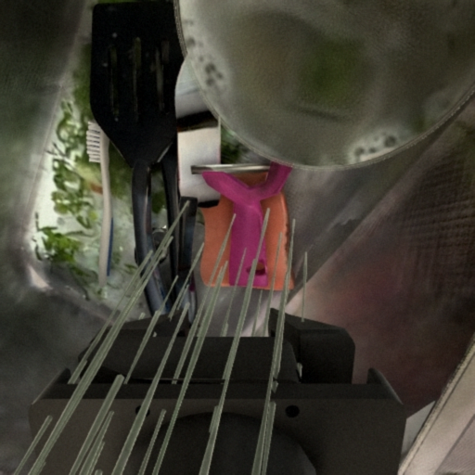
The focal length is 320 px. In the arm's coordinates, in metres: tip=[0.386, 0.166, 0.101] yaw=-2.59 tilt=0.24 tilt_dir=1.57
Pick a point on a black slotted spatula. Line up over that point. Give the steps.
Black slotted spatula: pixel (121, 29)
Spot straight below the gripper: (244, 245)
Error right in the image ≈ -0.092 m
Error up in the image ≈ 0.160 m
Image right, in the arm's axes = (cos(yaw), sin(yaw)) = (cos(-2.59), sin(-2.59)) = (-0.852, -0.524)
Image up, in the arm's axes = (-sin(yaw), cos(yaw)) = (0.524, -0.852)
Move = error right × image right + error up × image up = -0.092 × (-0.852, -0.524) + 0.160 × (0.524, -0.852) = (0.162, -0.088) m
New position = tip + move = (0.386, 0.166) + (0.162, -0.088) = (0.548, 0.078) m
Distance to move = √(0.162² + (-0.088)²) = 0.184 m
Lined up before the move (within 0.02 m)? 0.184 ≥ 0.02, so no
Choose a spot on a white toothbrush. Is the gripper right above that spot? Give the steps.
White toothbrush: pixel (95, 151)
Spot straight below the gripper: (244, 245)
Error right in the image ≈ -0.129 m
Error up in the image ≈ 0.073 m
Image right, in the arm's axes = (cos(yaw), sin(yaw)) = (cos(-2.59), sin(-2.59)) = (-0.852, -0.524)
Image up, in the arm's axes = (-sin(yaw), cos(yaw)) = (0.524, -0.852)
Move = error right × image right + error up × image up = -0.129 × (-0.852, -0.524) + 0.073 × (0.524, -0.852) = (0.148, 0.005) m
New position = tip + move = (0.386, 0.166) + (0.148, 0.005) = (0.534, 0.171) m
Distance to move = √(0.148² + 0.005²) = 0.148 m
Lined up (within 0.02 m)? 0.148 ≥ 0.02, so no
